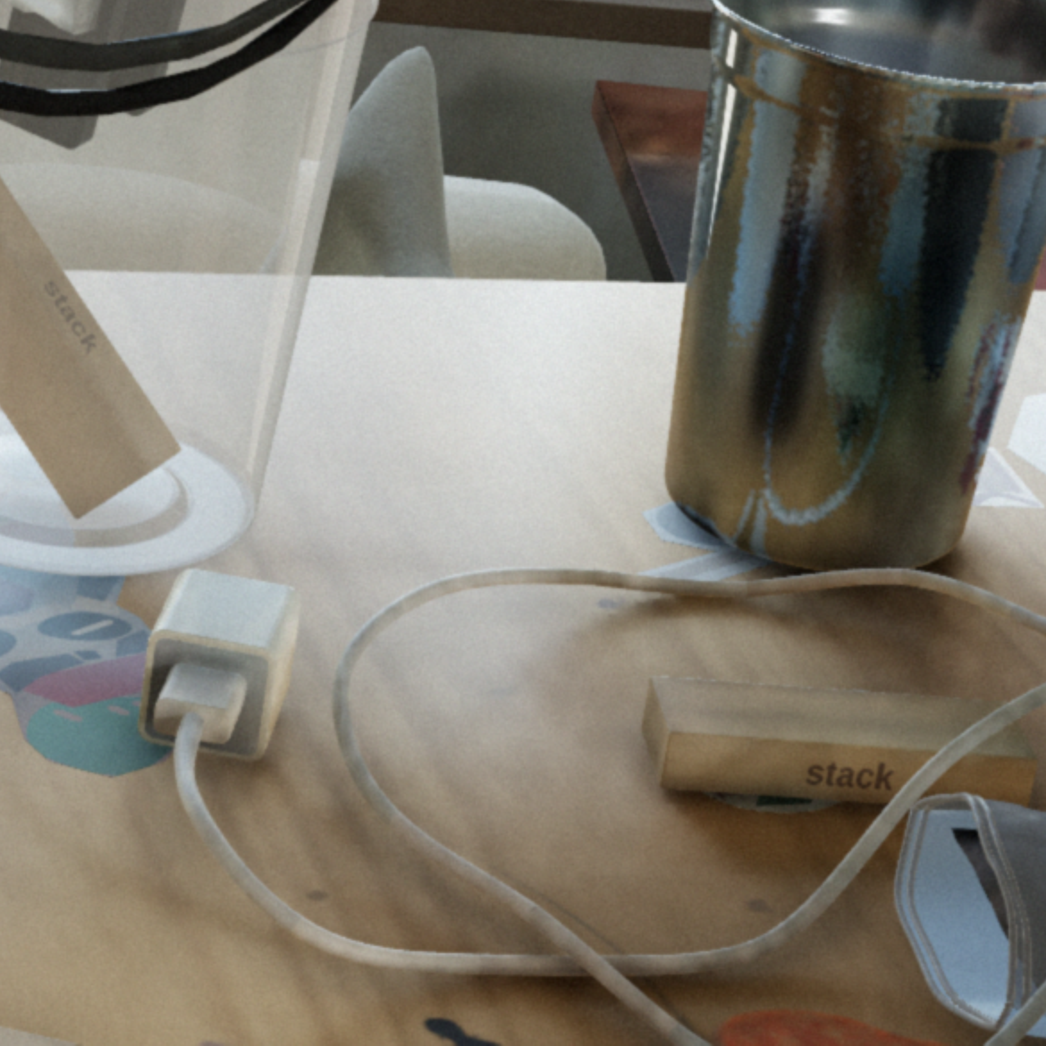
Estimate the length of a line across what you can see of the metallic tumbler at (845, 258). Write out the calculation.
Actual size ≈ 7.7 cm
Opposite edges: (690, 247), (1038, 272)
Size in pixels = √((1038 − 690)² + (272 − 247)²) = 349 px
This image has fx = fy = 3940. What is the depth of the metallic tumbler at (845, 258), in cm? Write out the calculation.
Depth = focal length × actual size ÷ size in pixels = 3940 × 7.7 ÷ 349 = 86.9 cm
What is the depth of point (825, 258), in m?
0.846
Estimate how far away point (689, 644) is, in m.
0.838
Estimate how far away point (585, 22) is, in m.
2.373
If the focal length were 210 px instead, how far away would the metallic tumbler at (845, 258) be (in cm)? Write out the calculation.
Depth = focal length × actual size ÷ size in pixels = 210 × 7.7 ÷ 349 = 4.6 cm
